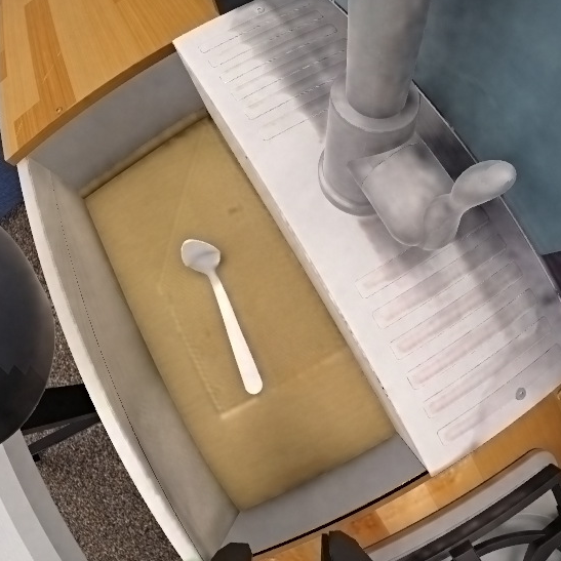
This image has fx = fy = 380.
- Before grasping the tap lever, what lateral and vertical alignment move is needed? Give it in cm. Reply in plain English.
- Approximately 5.3 centimetres right and 13.7 centimetres up.
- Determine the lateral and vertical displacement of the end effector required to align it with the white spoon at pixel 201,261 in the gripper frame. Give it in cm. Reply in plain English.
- About 6.8 centimetres left and 12.5 centimetres up.
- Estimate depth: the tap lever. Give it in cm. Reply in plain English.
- It's about 13.5 centimetres away.
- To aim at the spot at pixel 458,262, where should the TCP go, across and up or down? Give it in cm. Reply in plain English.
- About 9.1 centimetres right and 11.5 centimetres up.
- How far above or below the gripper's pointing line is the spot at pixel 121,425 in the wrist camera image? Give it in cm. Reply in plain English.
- Nudge it 1.8 centimetres up.
